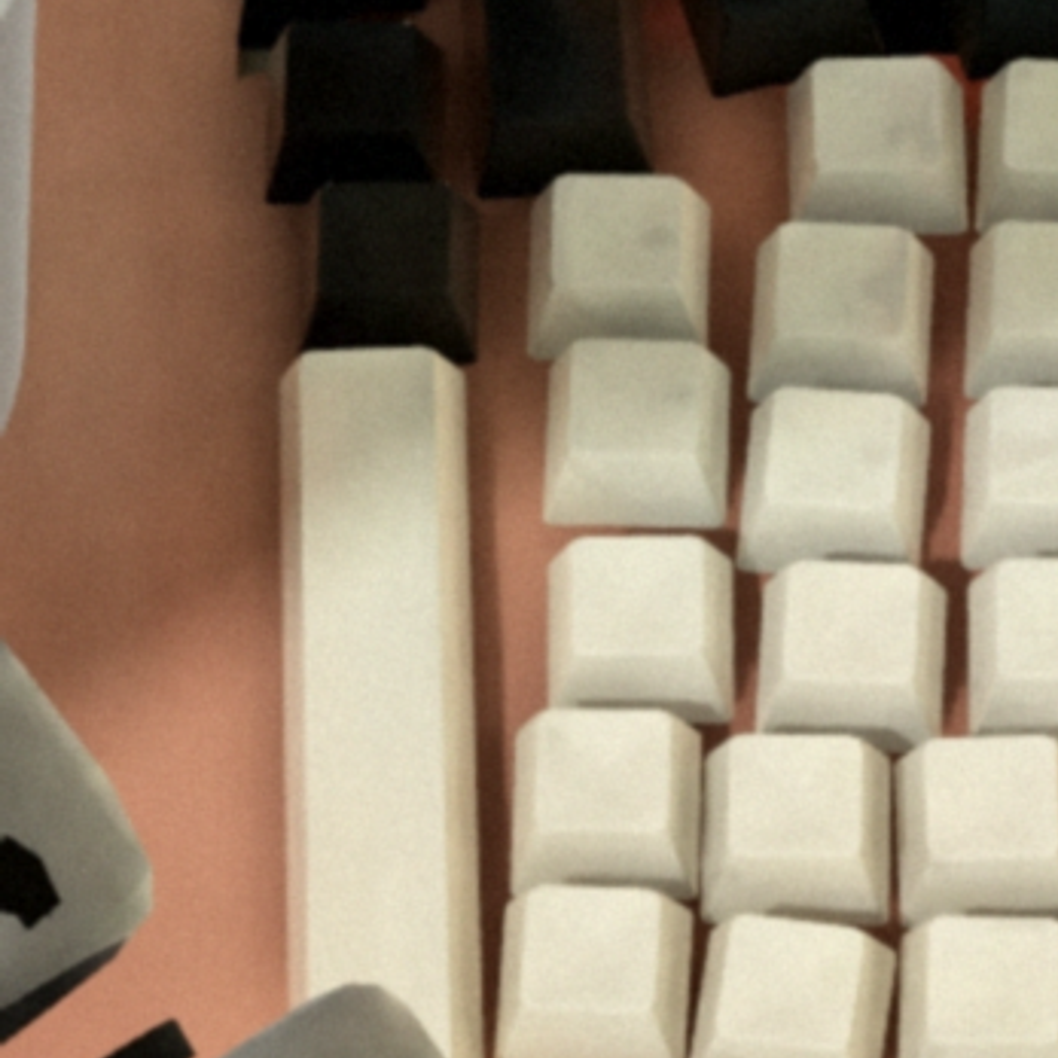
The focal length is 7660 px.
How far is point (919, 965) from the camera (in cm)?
70.9
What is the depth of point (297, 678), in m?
0.721
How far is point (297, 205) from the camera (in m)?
0.750
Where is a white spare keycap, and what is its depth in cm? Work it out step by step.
Location: (812, 1047)
Endpoints: (698, 1002), (886, 1030)
Span in pixels = sqrt((886 - 698)^2 + (1030 - 1002)^2) = 190 px
Actual span: about 1.8 cm
Depth = focal length * actual span / span in pixels = 7660 * 1.8 / 190 = 72.6 cm
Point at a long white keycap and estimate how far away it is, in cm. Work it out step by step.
Location: (407, 583)
Endpoints: (284, 734), (475, 728)
Span in pixels = sqrt((475 - 284)^2 + (734 - 728)^2) = 191 px
Actual span: about 1.8 cm
Depth = focal length * actual span / span in pixels = 7660 * 1.8 / 191 = 72.2 cm
